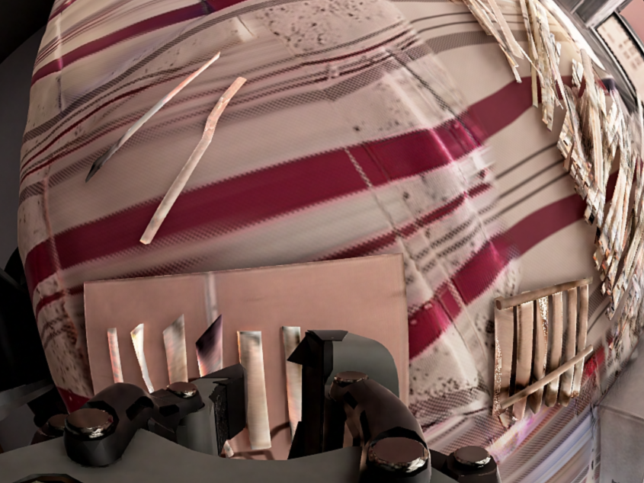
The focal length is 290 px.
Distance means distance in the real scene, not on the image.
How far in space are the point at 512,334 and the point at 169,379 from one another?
0.199 m

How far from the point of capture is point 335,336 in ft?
0.271

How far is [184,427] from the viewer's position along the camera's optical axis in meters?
0.054

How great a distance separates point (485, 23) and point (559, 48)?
11.5 cm

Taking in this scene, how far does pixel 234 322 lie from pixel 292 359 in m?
0.059

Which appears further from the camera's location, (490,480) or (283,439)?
(283,439)

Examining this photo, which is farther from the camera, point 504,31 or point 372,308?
point 504,31

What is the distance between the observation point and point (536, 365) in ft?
0.487

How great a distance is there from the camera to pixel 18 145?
86.0 cm

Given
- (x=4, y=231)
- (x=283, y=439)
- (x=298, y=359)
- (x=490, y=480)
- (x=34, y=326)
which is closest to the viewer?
(x=490, y=480)

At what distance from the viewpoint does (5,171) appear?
0.837 m

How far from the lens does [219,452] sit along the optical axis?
0.217ft

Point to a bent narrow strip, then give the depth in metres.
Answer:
(190, 168), 0.154 metres

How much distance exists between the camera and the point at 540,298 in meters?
0.156

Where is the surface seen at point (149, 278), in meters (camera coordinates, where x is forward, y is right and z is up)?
(0.134, -0.090, -0.019)

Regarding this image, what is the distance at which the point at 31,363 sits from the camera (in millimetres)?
332

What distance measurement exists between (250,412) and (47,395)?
812mm

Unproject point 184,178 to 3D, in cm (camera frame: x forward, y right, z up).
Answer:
(15.2, -7.8, 3.7)
